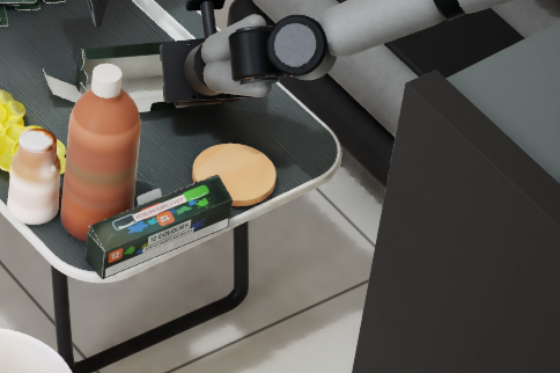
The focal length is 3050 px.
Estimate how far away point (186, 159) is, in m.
3.308
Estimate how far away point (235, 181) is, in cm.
326.9
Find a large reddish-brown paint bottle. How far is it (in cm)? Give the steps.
Pixel: (108, 131)
Edges: (66, 161), (136, 168)
Size in the image = sqrt((136 - 66)^2 + (168 - 161)^2) = 70 px
True size ≈ 7.3 cm
Distance = focal length * true size / size in the image = 3050 * 7.3 / 70 = 318.1 cm
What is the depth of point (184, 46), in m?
3.292
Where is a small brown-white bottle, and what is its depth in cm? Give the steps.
Pixel: (38, 209)
Edges: (10, 174), (60, 177)
Size in the image = sqrt((60 - 10)^2 + (177 - 174)^2) = 50 px
True size ≈ 5.2 cm
Distance = focal length * true size / size in the image = 3050 * 5.2 / 50 = 317.2 cm
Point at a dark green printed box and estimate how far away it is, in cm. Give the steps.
Pixel: (115, 234)
Edges: (85, 252), (229, 192)
Size in the image = sqrt((229 - 85)^2 + (252 - 192)^2) = 156 px
True size ≈ 16.8 cm
Distance = focal length * true size / size in the image = 3050 * 16.8 / 156 = 328.5 cm
